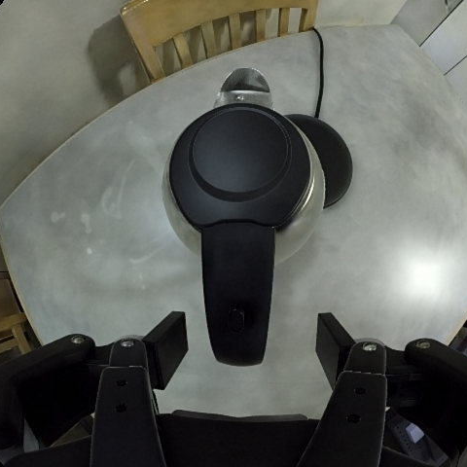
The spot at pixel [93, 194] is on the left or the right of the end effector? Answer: left
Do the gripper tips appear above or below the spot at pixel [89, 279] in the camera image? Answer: below
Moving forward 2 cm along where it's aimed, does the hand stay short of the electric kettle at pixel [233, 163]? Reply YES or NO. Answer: NO
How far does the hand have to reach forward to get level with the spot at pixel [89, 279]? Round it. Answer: 18 cm
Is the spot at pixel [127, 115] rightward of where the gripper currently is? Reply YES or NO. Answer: NO
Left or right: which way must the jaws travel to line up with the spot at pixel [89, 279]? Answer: left
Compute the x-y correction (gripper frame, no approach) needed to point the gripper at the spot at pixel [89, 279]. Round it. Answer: left by 25 cm and down by 2 cm
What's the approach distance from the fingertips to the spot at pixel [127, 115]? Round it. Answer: 21 cm
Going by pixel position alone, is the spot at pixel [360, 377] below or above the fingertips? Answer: below
